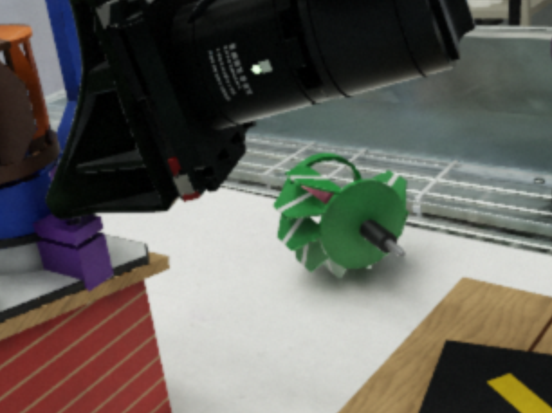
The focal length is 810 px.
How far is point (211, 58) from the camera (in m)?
0.330
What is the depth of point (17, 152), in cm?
40.9
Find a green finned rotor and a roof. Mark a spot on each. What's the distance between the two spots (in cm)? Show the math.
Green finned rotor: pixel (376, 215), depth ≈ 57.9 cm
Roof: pixel (35, 363), depth ≈ 40.4 cm
Offset across the image ≈ 21.5 cm
Depth offset = 57.9 - 40.4 = 17.5 cm
Straight-line distance = √(offset across the image² + depth offset²) = √(21.5² + 17.5²) = 27.7 cm
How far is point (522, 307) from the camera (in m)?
0.375
